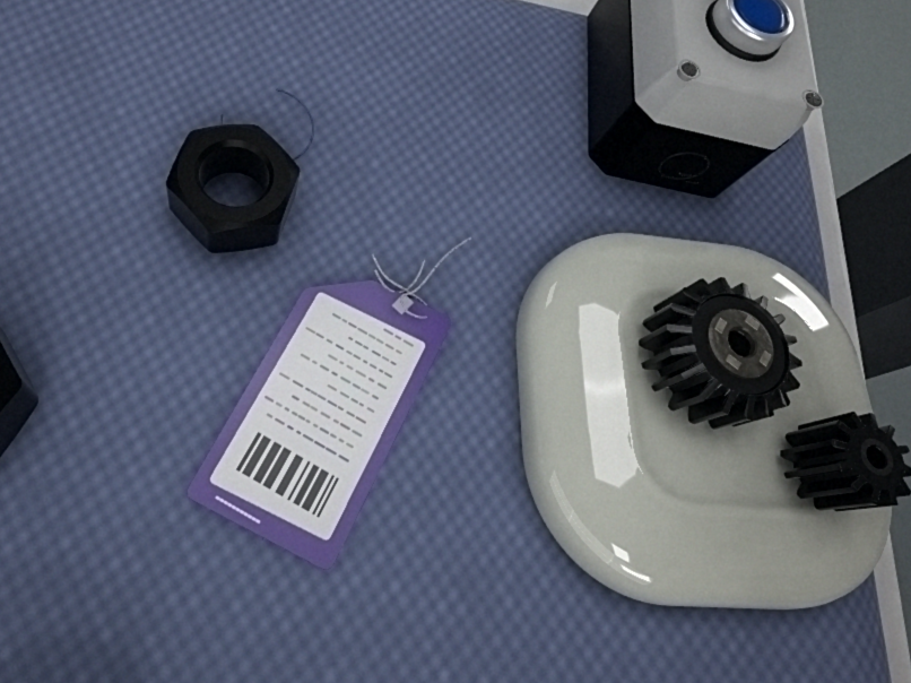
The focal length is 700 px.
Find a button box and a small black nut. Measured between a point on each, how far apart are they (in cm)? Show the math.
Button box: pixel (656, 45), depth ≈ 28.3 cm
Small black nut: pixel (228, 228), depth ≈ 25.3 cm
Gap across the image ≈ 18.4 cm
Depth gap = 28.3 - 25.3 = 3.0 cm
Total distance = √(gap across the image² + depth gap²) = √(18.4² + 3.0²) = 18.6 cm
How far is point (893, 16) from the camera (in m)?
1.598
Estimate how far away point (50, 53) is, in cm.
29.3
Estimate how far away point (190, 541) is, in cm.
23.0
